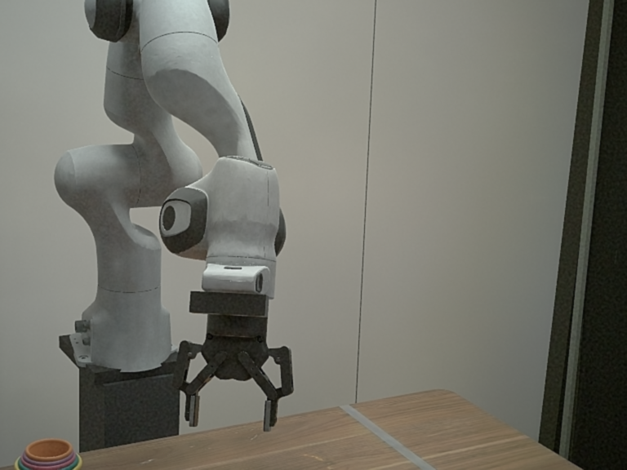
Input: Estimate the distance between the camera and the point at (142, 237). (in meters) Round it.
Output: 1.7
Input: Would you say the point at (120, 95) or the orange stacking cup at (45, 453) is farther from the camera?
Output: point at (120, 95)
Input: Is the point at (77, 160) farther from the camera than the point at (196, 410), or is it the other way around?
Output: point at (77, 160)
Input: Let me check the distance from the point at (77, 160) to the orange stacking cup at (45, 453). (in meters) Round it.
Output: 0.5
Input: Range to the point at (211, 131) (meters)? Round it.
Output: 1.4
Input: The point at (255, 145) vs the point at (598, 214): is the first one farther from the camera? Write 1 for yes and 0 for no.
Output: 0
